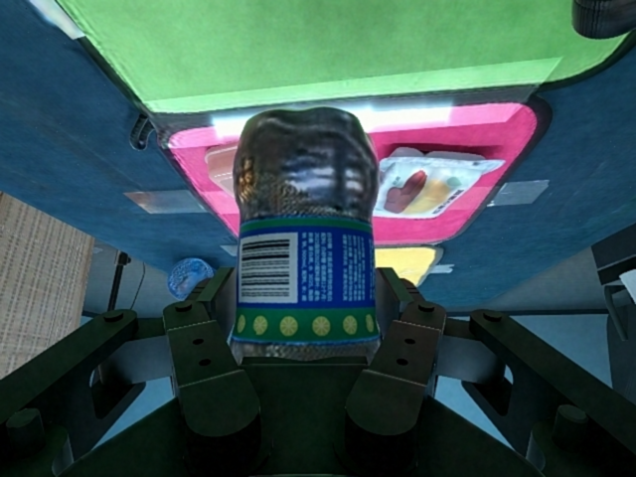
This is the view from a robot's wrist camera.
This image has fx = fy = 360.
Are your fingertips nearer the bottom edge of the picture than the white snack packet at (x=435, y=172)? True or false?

true

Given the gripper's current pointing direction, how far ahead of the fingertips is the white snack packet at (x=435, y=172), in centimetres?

14.4

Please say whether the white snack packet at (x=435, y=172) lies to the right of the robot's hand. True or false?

true

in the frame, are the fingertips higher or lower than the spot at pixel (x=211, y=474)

higher

